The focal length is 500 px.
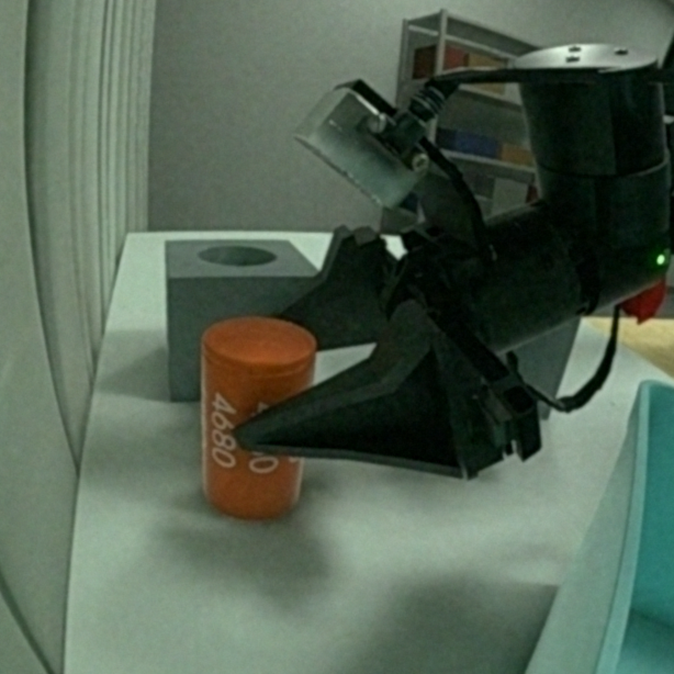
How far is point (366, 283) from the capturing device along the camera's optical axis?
25.1cm

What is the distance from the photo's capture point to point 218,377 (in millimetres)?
186

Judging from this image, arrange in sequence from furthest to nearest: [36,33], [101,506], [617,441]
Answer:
[617,441]
[101,506]
[36,33]

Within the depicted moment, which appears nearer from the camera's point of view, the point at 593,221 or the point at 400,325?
the point at 400,325

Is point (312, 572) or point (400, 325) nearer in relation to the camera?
point (400, 325)

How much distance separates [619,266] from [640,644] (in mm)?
159

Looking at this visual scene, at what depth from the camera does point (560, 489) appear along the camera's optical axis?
0.259 m

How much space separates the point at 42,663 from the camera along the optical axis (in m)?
0.121

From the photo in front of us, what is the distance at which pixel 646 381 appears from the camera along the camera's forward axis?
6.31 inches

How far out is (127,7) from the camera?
20.94 inches

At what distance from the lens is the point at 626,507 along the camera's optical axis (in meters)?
0.099

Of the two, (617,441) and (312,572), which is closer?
(312,572)

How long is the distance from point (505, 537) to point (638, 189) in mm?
166

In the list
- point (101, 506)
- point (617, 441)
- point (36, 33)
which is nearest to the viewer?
point (36, 33)

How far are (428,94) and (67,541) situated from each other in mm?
216

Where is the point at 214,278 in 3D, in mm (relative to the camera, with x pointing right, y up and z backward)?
(-67, 33, -269)

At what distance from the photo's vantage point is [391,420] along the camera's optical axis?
17.9cm

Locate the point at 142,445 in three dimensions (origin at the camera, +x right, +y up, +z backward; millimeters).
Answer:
(-104, -57, -250)

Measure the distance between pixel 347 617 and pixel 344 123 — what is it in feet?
0.579

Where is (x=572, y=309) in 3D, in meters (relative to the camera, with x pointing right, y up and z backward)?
(0.099, 0.013, -0.195)

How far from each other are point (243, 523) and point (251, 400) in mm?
65

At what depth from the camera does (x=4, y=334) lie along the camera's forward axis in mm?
126

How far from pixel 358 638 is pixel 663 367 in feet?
1.806
